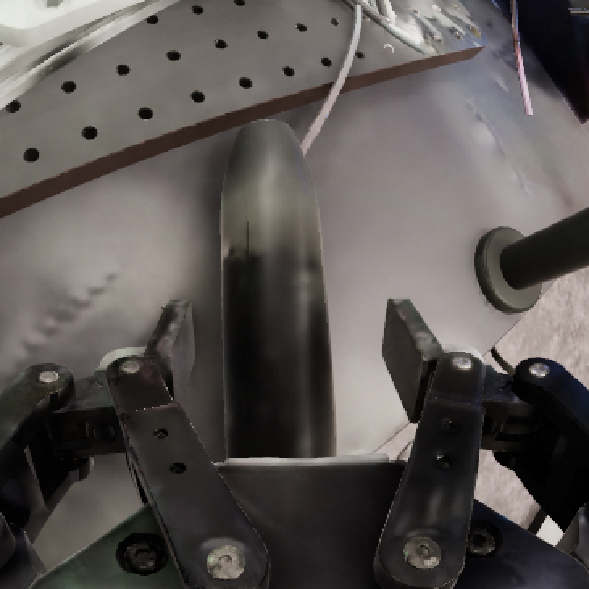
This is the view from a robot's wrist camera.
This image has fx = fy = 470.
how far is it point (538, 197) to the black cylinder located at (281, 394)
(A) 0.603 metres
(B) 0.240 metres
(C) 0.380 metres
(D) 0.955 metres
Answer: B
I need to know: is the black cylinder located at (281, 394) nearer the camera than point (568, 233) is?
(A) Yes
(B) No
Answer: A
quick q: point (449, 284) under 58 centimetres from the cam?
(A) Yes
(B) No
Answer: A
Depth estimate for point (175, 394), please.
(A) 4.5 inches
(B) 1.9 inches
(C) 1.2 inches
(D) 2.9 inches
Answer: A
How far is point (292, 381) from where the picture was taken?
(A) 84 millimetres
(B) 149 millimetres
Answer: B
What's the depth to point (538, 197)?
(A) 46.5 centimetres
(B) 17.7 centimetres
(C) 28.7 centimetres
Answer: C
